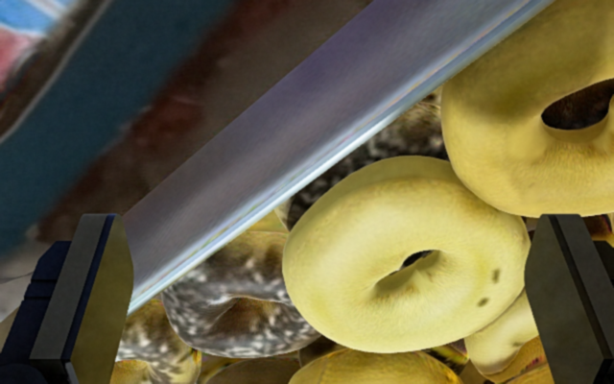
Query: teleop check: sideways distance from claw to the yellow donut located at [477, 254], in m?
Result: 0.049 m to the right
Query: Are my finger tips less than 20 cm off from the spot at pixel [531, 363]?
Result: Yes
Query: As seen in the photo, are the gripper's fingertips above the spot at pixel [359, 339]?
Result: Yes
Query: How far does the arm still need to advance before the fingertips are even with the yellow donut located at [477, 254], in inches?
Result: Roughly 1.7 in
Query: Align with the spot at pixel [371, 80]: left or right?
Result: Right
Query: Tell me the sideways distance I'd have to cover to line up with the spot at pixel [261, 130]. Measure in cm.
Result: 2.1 cm to the left
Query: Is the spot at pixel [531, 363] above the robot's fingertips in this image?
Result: No
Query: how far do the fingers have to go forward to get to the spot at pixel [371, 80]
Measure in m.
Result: Roughly 0.068 m
